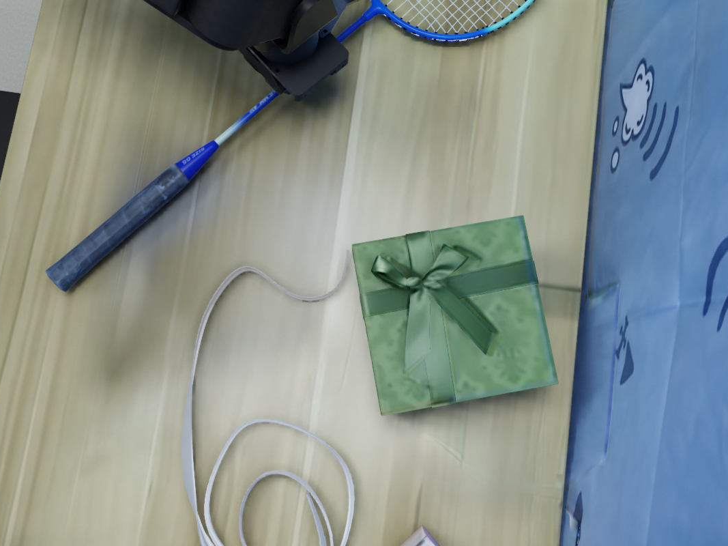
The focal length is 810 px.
| measured depth of the long white strip at x=187, y=443 | 78 centimetres. |
| measured depth of point x=467, y=91 | 84 centimetres. |
| measured depth of point x=393, y=484 | 78 centimetres. |
